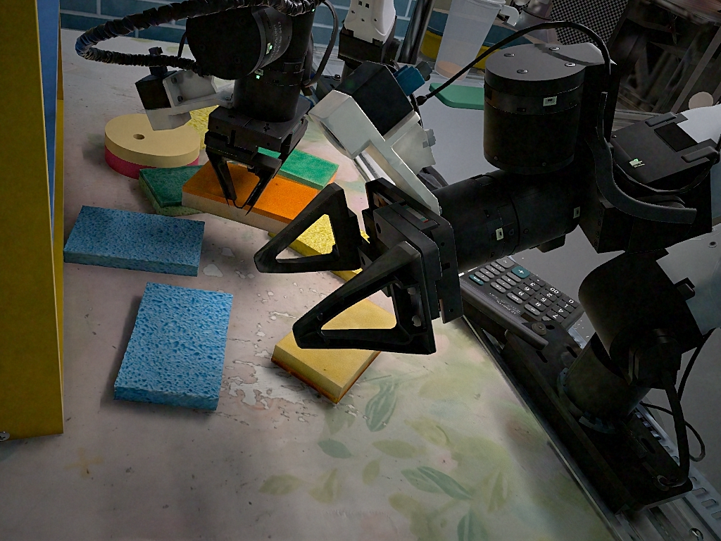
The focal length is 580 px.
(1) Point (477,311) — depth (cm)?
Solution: 61.5 cm
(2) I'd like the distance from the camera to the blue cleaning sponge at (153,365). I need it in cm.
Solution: 45.2 cm
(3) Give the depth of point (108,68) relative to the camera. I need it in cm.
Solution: 87.2 cm
